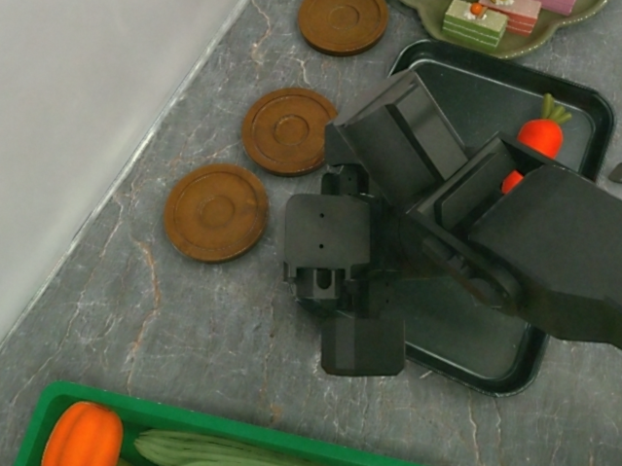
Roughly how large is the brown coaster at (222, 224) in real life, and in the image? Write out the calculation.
Actual span ≈ 11.2 cm
Opposite edges: (163, 214), (270, 214)
Span in the image = 270 − 163 = 107 px
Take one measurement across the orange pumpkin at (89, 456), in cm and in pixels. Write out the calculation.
Actual span ≈ 5.8 cm
Opposite edges: (46, 445), (116, 463)
Span in the image = √((116 − 46)² + (463 − 445)²) = 72 px
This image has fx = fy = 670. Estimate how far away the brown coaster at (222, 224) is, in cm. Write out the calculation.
Depth = focal length × actual span ÷ span in the image = 670 × 11.2 ÷ 107 = 70.1 cm
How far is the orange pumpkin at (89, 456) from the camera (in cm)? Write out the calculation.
Depth = focal length × actual span ÷ span in the image = 670 × 5.8 ÷ 72 = 54.0 cm
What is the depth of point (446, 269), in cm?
35.1
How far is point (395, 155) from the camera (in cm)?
37.5
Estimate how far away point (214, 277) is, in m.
0.670
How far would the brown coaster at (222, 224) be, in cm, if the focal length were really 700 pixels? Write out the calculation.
Depth = focal length × actual span ÷ span in the image = 700 × 11.2 ÷ 107 = 73.3 cm
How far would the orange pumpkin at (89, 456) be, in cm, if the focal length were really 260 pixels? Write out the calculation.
Depth = focal length × actual span ÷ span in the image = 260 × 5.8 ÷ 72 = 20.9 cm
